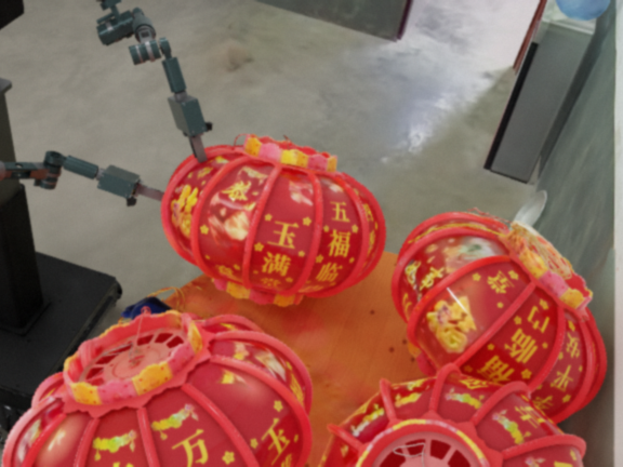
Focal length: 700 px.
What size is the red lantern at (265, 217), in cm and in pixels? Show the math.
True span ~ 59.6 cm
Endpoints: (169, 180), (377, 262)
Span in the image = sqrt((377 - 169)**2 + (262 - 180)**2) = 224 px
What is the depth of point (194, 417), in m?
1.22
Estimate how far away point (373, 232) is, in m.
1.87
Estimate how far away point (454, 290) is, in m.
1.59
